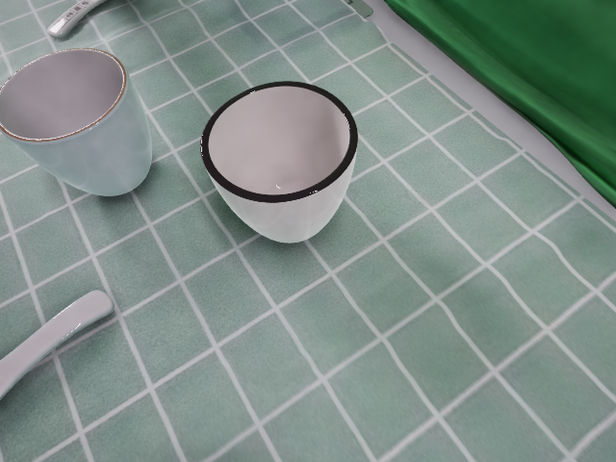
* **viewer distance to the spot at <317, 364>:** 22.2 centimeters.
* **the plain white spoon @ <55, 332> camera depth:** 22.4 centimeters.
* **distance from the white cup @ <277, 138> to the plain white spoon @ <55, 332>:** 16.3 centimeters.
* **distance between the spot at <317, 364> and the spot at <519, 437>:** 10.4 centimeters.
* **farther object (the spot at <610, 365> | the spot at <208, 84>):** The spot at <208, 84>.
